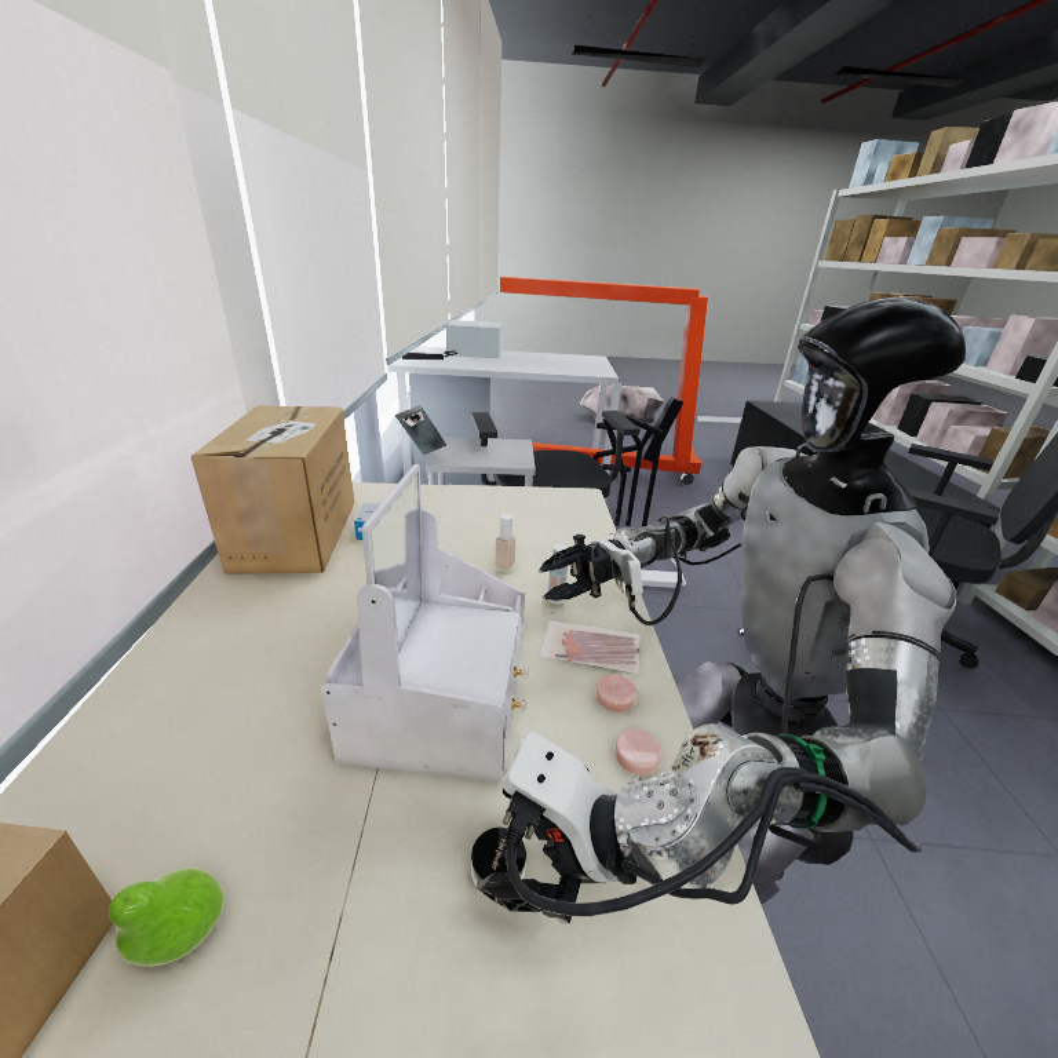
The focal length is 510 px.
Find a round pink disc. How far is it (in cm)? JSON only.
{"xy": [612, 686], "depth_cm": 68.9}
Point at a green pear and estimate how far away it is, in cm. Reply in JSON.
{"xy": [179, 900], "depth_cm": 41.4}
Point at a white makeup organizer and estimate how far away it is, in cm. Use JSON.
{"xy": [463, 627], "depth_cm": 62.6}
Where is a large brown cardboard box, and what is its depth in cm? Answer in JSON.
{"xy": [284, 510], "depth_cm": 84.7}
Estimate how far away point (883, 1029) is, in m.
1.004
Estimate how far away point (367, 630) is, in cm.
48.7
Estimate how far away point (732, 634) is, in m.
2.038
